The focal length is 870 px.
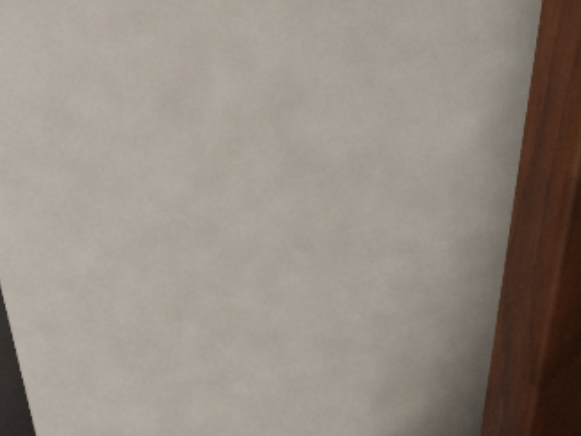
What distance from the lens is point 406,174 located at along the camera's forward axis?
0.316 feet

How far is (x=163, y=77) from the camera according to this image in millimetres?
91

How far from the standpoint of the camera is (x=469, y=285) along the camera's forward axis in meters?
0.10

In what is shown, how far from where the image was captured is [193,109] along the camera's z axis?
9.2cm

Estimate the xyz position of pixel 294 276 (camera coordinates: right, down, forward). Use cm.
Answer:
(0.0, 0.7, 10.3)

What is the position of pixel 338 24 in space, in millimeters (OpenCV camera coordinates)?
(5, -19, 88)

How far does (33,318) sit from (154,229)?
0.066 feet

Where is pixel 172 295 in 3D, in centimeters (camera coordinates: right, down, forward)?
(-1.4, 0.9, 10.4)

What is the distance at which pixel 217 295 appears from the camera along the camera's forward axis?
104 mm

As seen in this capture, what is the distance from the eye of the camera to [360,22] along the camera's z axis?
0.09 metres

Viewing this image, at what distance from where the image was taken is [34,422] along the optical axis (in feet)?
0.37

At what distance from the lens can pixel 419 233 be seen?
0.328ft

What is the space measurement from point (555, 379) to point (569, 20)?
3.4cm

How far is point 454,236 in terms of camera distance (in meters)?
0.10
